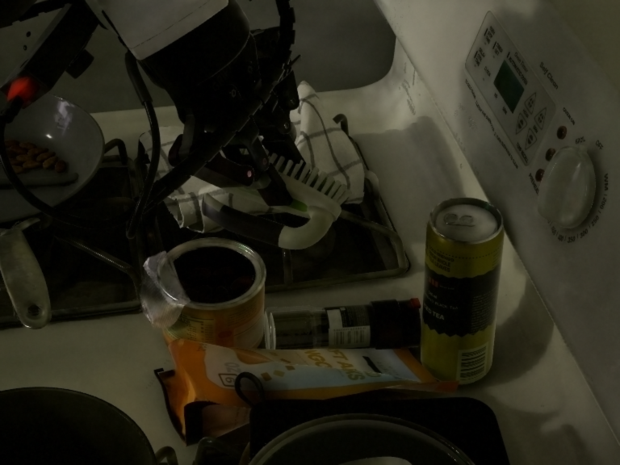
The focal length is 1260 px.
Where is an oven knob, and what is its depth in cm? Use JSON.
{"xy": [572, 168], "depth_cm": 82.0}
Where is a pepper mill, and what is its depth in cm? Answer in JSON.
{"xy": [319, 327], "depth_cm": 98.5}
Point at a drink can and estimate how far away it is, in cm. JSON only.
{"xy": [475, 284], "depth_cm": 91.9}
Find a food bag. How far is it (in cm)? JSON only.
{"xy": [196, 408], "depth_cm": 87.9}
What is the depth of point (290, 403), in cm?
88.3
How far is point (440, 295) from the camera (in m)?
0.933
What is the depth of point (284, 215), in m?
1.134
